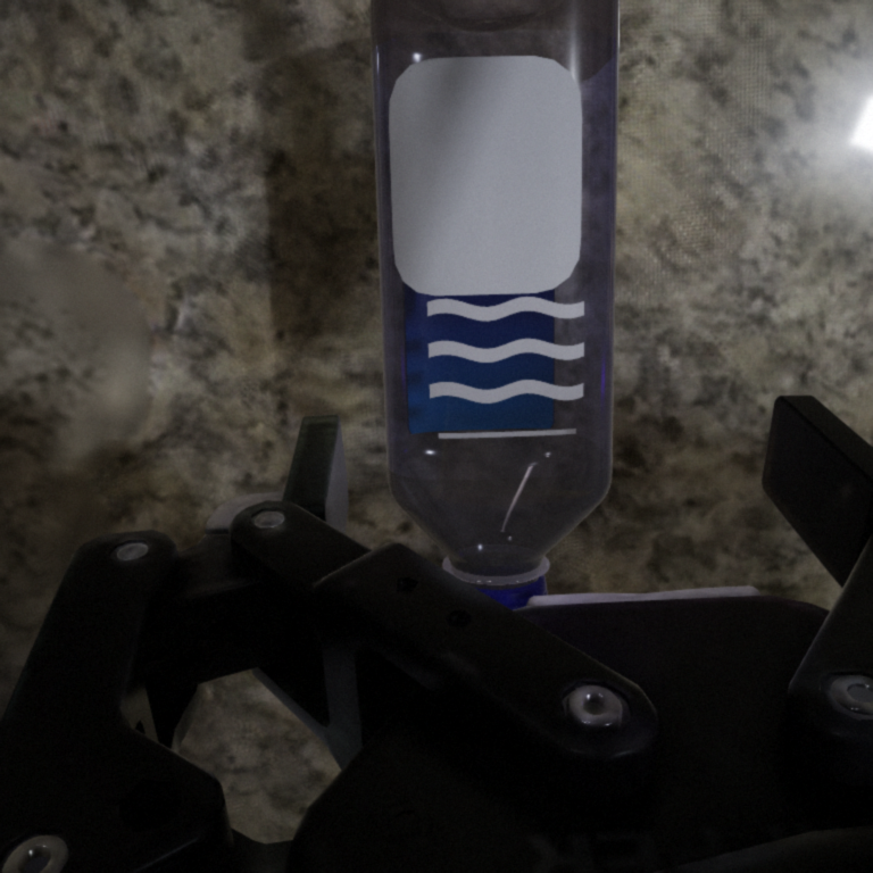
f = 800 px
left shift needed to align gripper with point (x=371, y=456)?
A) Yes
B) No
A) Yes

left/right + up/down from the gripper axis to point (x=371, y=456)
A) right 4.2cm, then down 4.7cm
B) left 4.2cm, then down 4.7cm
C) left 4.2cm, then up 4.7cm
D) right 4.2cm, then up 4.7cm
B) left 4.2cm, then down 4.7cm

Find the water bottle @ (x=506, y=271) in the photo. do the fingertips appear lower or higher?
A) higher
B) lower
B) lower

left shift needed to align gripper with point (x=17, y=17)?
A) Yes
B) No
A) Yes

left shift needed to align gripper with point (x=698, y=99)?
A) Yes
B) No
B) No

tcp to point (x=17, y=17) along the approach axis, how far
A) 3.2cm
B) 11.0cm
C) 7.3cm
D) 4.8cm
B) 11.0cm

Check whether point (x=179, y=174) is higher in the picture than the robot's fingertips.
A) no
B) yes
B) yes

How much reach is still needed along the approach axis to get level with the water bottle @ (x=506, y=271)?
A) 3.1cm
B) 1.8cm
A) 3.1cm

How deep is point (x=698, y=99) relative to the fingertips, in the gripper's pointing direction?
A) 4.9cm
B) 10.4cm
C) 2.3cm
B) 10.4cm

